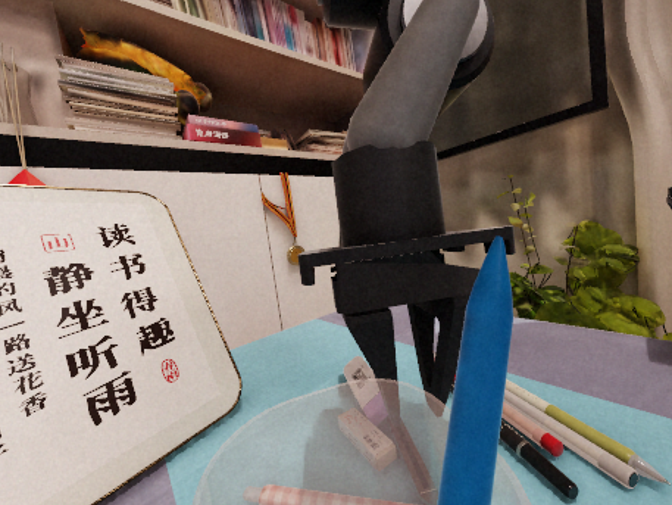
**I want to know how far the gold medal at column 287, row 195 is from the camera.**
25.7 inches

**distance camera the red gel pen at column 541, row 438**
6.2 inches

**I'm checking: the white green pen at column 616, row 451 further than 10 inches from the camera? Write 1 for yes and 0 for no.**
0

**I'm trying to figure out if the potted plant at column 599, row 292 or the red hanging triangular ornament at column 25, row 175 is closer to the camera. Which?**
the red hanging triangular ornament

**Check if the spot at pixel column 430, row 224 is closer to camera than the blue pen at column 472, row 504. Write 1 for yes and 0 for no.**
0

